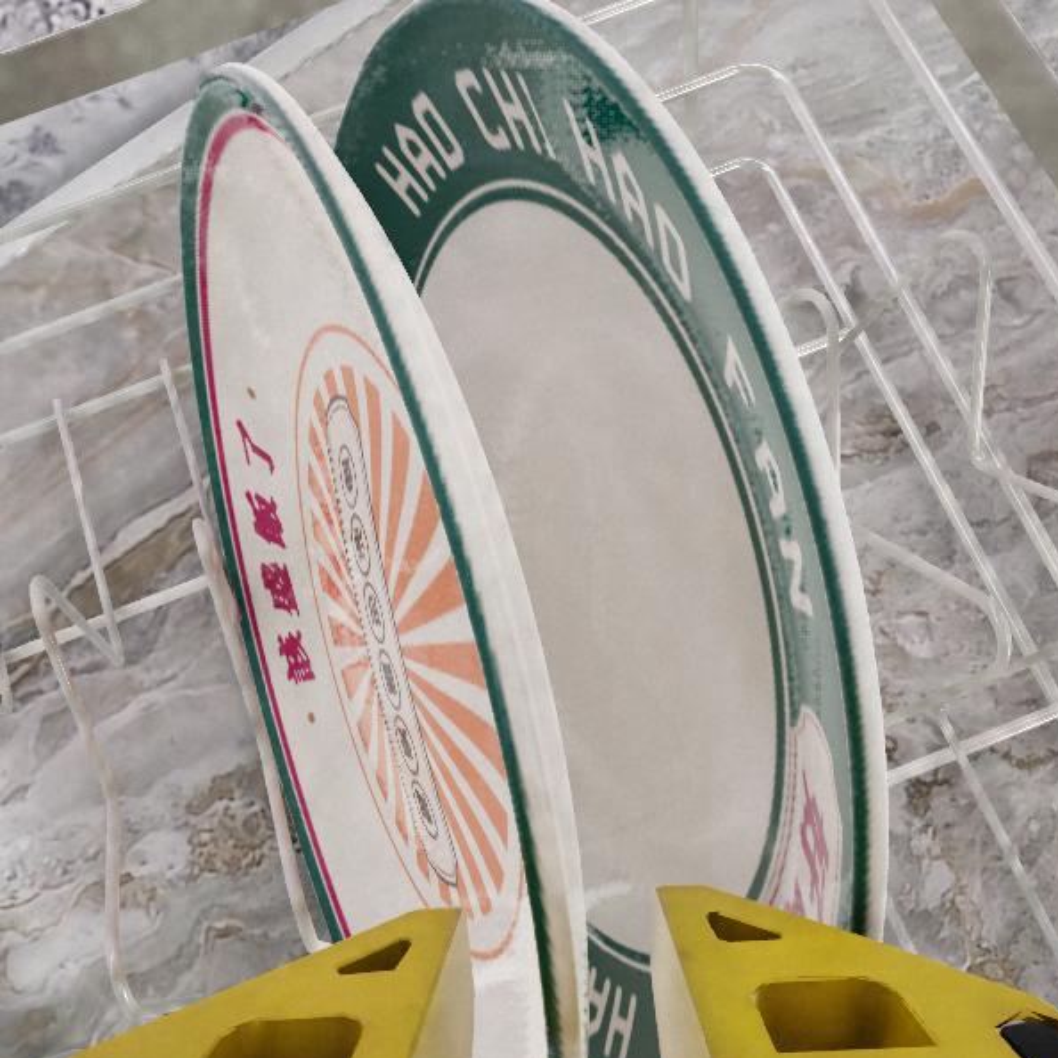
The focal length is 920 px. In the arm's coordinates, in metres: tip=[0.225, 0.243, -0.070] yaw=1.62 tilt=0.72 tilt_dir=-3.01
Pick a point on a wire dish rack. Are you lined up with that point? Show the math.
Wire dish rack: at (914, 768)
Where the gripper would land if lowered straight down: (570, 921)
Offset right in the image ~ 0.073 m
Offset up in the image ~ 0.020 m
Image right, in the arm's axes = (cos(yaw), sin(yaw)) = (cos(1.62), sin(1.62)) = (-0.049, 0.999)
Image up, in the arm's axes = (-sin(yaw), cos(yaw)) = (-0.999, -0.049)
Move = offset right * image right + offset up * image up = 0.073 * (-0.049, 0.999) + 0.020 * (-0.999, -0.049) = (-0.024, 0.072) m
Goal = tip + move = (0.225, 0.243) + (-0.024, 0.072) = (0.201, 0.315) m
Length of the move = sqrt((-0.024)**2 + 0.072**2) = 0.076 m
Lined up (within 0.02 m)? 0.076 >= 0.02, so no
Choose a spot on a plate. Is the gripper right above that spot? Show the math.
Plate: at (355, 560)
Where the gripper would land if lowered straight down: (570, 921)
Offset right in the image ~ -0.039 m
Offset up in the image ~ 0.060 m
Image right, in the arm's axes = (cos(yaw), sin(yaw)) = (cos(1.62), sin(1.62)) = (-0.049, 0.999)
Image up, in the arm's axes = (-sin(yaw), cos(yaw)) = (-0.999, -0.049)
Move = offset right * image right + offset up * image up = -0.039 * (-0.049, 0.999) + 0.060 * (-0.999, -0.049) = (-0.058, -0.042) m
Goal = tip + move = (0.225, 0.243) + (-0.058, -0.042) = (0.167, 0.201) m
Length of the move = sqrt((-0.058)**2 + (-0.042)**2) = 0.072 m
Lined up (within 0.02 m)? 0.072 >= 0.02, so no
